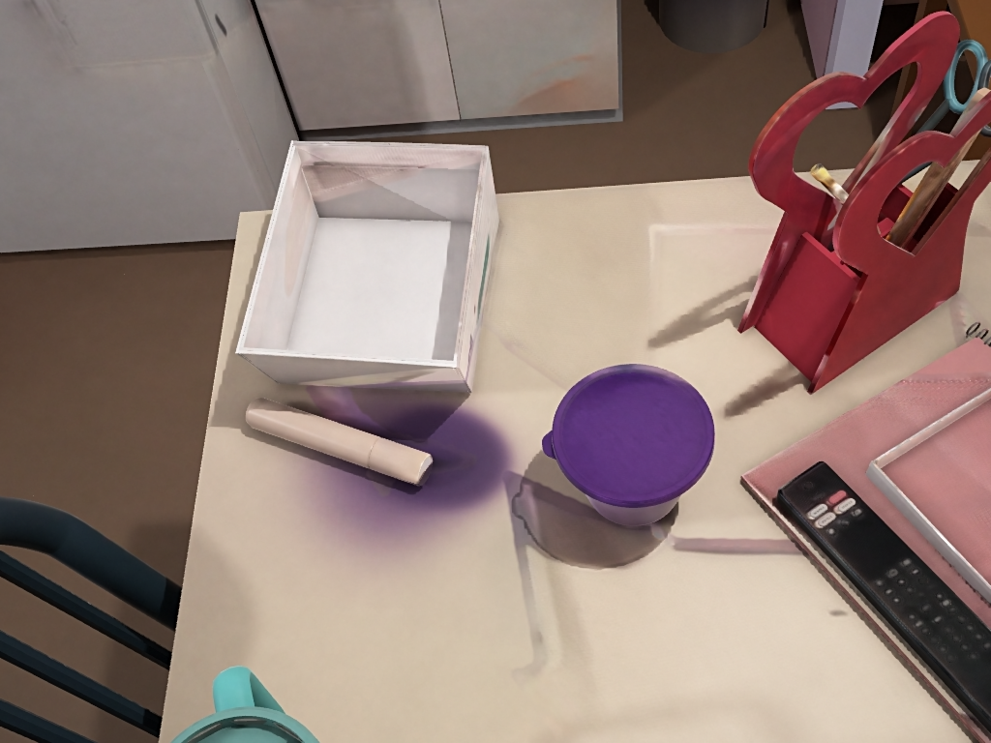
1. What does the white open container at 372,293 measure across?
18.8 cm
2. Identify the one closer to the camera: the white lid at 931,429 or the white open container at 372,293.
The white lid
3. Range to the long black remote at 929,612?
72.4 cm
